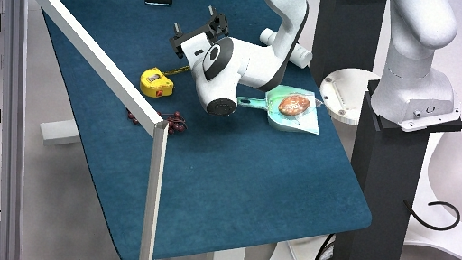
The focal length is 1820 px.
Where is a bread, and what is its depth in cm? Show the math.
Pixel: (292, 106)
Edges: (290, 120), (302, 94)
Span in the image = sqrt((302 - 290)^2 + (120 - 94)^2) = 29 px
Real span ≈ 7.2 cm
Depth = focal length * real span / span in the image = 1820 * 7.2 / 29 = 451.9 cm
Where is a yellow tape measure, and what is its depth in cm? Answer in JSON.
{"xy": [151, 78], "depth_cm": 448.0}
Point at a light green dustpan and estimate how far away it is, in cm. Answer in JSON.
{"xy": [285, 124], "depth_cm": 445.9}
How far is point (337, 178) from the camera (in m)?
4.349
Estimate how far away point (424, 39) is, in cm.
420.3
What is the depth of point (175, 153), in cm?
435.9
